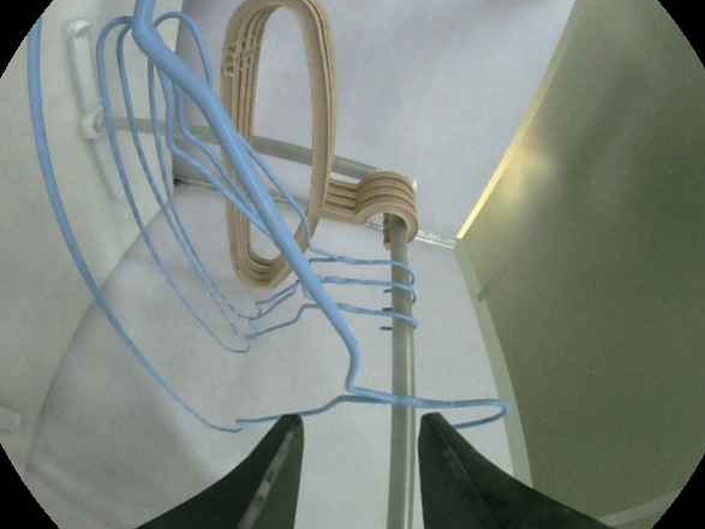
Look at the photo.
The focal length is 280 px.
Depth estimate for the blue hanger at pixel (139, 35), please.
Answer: 2.5 centimeters
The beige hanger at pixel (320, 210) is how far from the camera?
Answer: 29.3 centimeters
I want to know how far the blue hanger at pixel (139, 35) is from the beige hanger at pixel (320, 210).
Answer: 26.8 centimeters
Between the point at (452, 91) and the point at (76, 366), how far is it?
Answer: 103.5 centimeters
